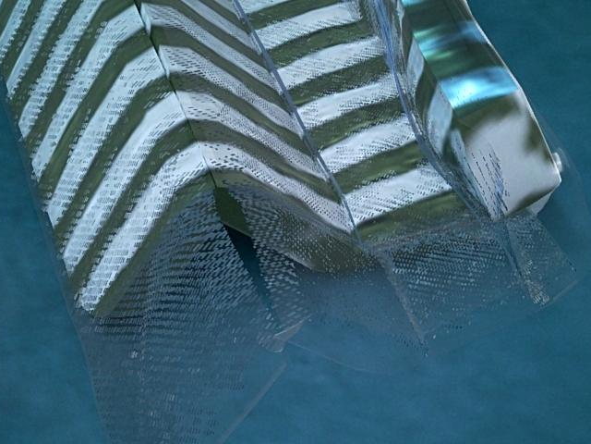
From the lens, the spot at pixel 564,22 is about 45 cm away.
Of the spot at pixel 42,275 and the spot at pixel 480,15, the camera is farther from the spot at pixel 480,15.
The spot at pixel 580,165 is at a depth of 40 cm.
